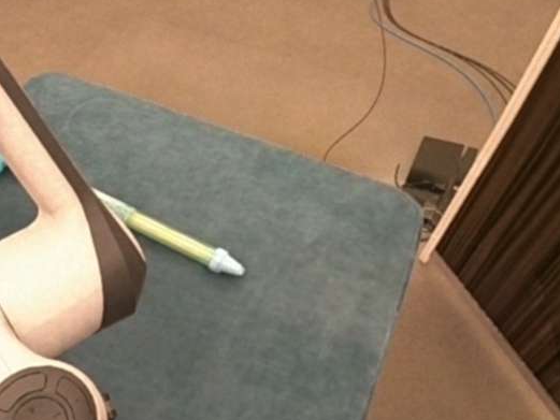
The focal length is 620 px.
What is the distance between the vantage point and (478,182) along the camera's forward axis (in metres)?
1.55

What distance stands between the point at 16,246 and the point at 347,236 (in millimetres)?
575

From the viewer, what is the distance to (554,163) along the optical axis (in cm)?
133.4

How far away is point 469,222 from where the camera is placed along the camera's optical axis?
63.79 inches

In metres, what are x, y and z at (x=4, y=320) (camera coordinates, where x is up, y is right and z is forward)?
(-0.074, -0.183, 0.394)

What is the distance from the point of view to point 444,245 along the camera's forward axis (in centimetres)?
173.6

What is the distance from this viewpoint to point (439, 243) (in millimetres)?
1755

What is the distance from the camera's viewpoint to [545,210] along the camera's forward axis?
4.560ft

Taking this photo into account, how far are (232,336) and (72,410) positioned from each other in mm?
440

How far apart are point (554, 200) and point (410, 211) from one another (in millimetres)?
537

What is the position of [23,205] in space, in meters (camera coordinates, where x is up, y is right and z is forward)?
(0.007, -0.380, 0.880)

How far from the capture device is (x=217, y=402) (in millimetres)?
739

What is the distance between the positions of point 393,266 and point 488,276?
79.9 centimetres

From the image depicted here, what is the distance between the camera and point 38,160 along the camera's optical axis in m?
0.41
